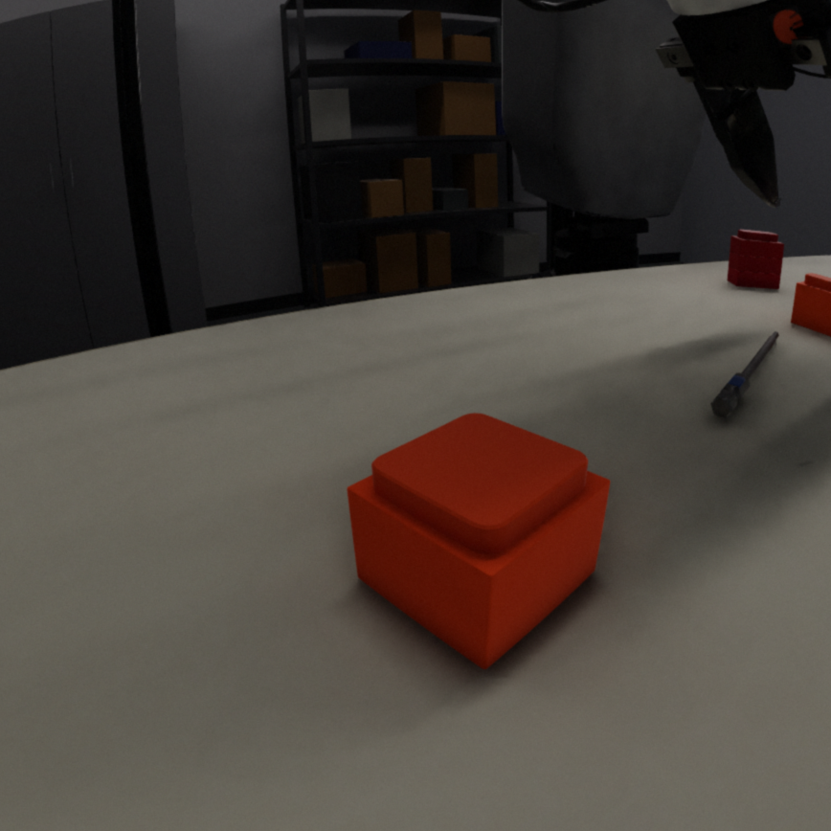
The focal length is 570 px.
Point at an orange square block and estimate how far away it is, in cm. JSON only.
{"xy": [447, 533], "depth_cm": 7.9}
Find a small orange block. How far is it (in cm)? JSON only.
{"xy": [825, 305], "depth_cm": 20.7}
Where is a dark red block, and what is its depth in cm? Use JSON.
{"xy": [744, 263], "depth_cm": 28.6}
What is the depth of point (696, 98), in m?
0.42
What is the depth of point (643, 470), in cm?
12.7
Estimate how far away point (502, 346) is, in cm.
21.1
